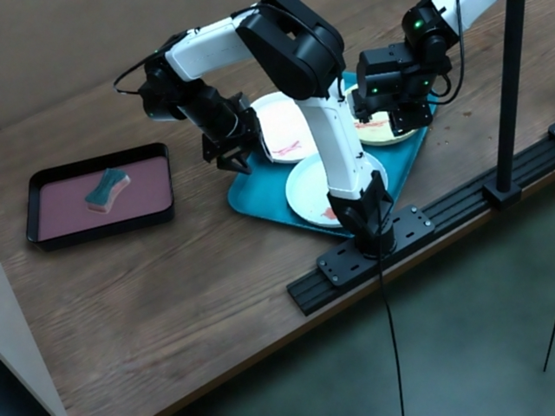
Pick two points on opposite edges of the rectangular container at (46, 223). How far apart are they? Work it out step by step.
True span ≈ 26.6 cm
Edge pixels: (27, 215), (171, 180)
Apparent span = √((171 - 27)² + (215 - 180)²) = 148 px
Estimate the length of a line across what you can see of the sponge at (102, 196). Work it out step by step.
True span ≈ 9.8 cm
Edge pixels: (91, 212), (121, 170)
Apparent span = √((121 - 91)² + (212 - 170)²) = 52 px
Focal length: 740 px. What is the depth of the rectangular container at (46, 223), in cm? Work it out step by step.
Distance = focal length · true span / apparent span = 740 · 26.6 / 148 = 133.0 cm
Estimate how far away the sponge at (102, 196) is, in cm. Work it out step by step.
Distance = focal length · true span / apparent span = 740 · 9.8 / 52 = 139.5 cm
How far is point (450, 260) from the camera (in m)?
2.134
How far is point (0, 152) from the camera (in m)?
1.539
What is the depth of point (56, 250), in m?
1.339
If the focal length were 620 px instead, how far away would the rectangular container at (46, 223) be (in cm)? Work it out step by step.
Distance = focal length · true span / apparent span = 620 · 26.6 / 148 = 111.4 cm
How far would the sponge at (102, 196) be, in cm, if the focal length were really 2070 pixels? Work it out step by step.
Distance = focal length · true span / apparent span = 2070 · 9.8 / 52 = 390.1 cm
